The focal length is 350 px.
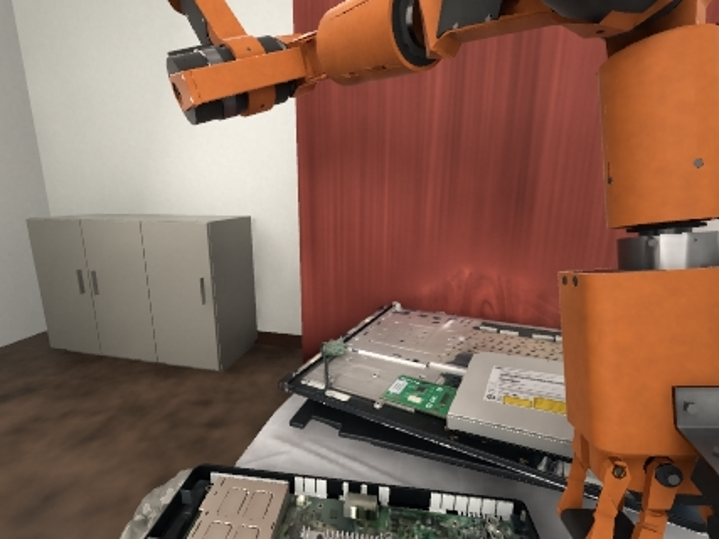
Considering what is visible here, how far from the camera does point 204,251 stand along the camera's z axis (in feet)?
5.706

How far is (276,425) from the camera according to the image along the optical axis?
38.9 cm

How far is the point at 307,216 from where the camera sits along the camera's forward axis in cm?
64.3

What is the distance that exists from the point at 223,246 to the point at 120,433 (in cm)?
96.0

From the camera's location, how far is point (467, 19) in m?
0.201

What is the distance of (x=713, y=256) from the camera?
0.160 metres

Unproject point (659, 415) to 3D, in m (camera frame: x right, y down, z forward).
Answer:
(0.129, 0.063, 0.161)

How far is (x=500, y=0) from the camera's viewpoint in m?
0.185

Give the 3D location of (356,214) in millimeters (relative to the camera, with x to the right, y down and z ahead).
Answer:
(-8, -95, 614)

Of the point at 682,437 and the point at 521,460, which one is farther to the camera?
the point at 521,460

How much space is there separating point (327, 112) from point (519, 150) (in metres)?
0.307

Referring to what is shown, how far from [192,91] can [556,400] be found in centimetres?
40.7

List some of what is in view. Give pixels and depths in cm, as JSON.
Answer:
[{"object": "silver laptop cover", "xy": [415, 351], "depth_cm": 44.4}]

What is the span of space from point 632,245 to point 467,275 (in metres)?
0.406

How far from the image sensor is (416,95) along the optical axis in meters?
0.545

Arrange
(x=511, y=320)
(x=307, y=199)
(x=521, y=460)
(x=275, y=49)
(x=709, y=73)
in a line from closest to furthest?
1. (x=709, y=73)
2. (x=521, y=460)
3. (x=275, y=49)
4. (x=511, y=320)
5. (x=307, y=199)

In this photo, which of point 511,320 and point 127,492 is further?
point 127,492

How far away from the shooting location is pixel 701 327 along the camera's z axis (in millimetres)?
158
